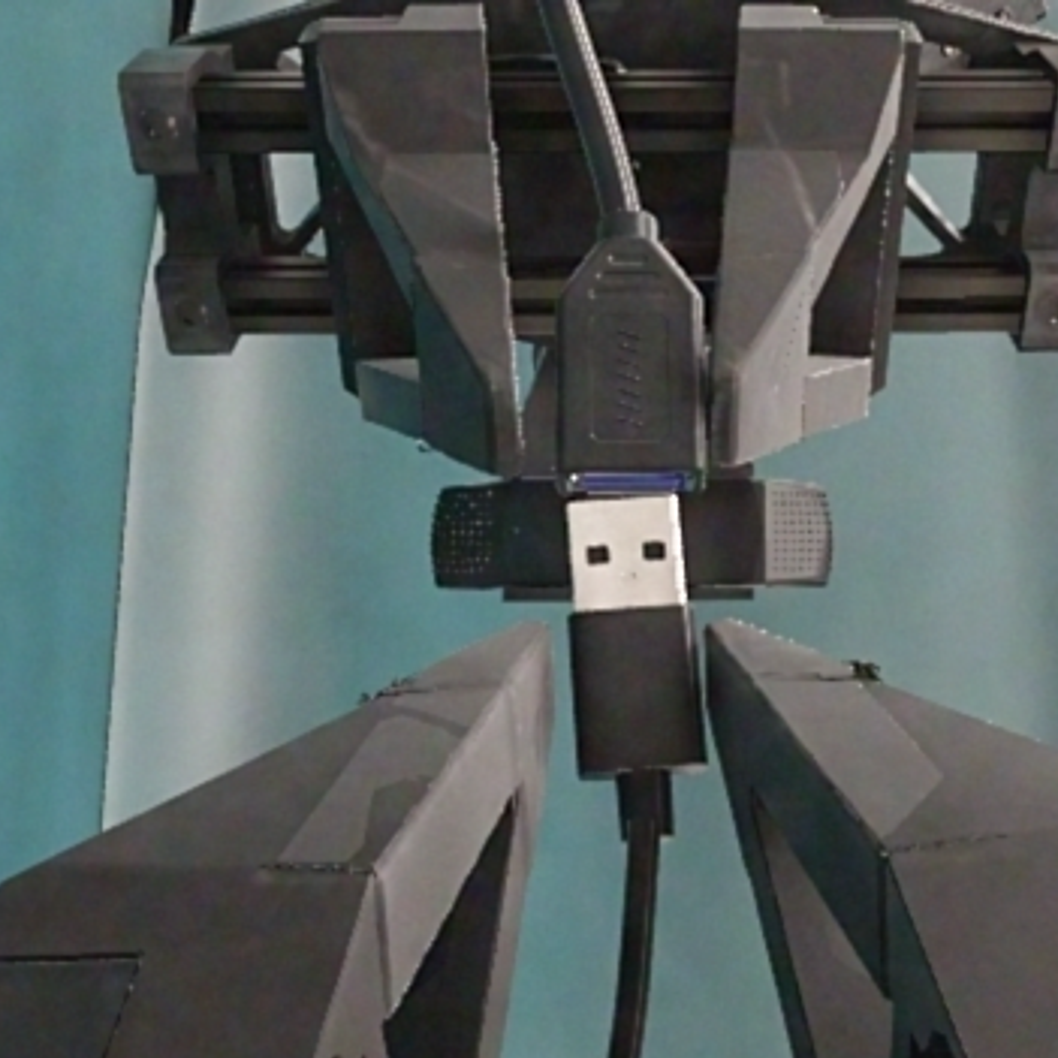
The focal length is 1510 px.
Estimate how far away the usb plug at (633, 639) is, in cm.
16.7
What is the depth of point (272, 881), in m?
0.093
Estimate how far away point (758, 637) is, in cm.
15.4
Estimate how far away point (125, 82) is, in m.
0.223
